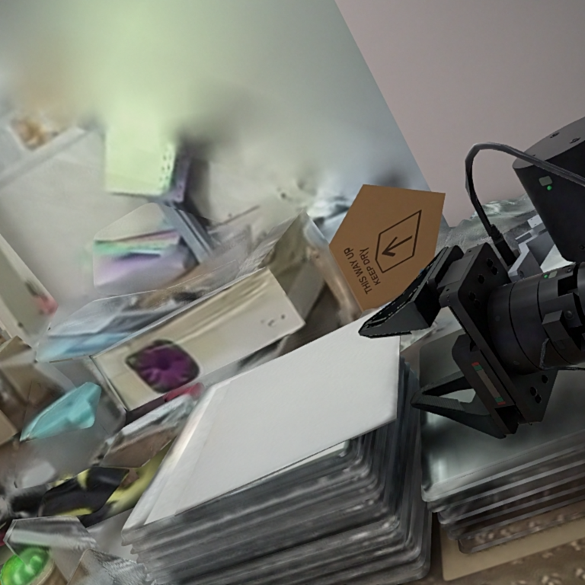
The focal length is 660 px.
is the camera less than 80 cm away from pixel [496, 430]
Answer yes or no.

Yes

Is the white rectangular panel at pixel [248, 419] or the white box at pixel [142, 366] the nearer one?

The white rectangular panel

Find out if pixel [425, 436] is farther than 79 cm from the camera
Answer yes or no.

No

How far does the camera sit from pixel [143, 525]? Measure in centimetres.

Roughly 48.2 cm

Distance, the white box at pixel [142, 366] to pixel [425, 436]? Measure in centimetres.

Roughly 40.7 cm

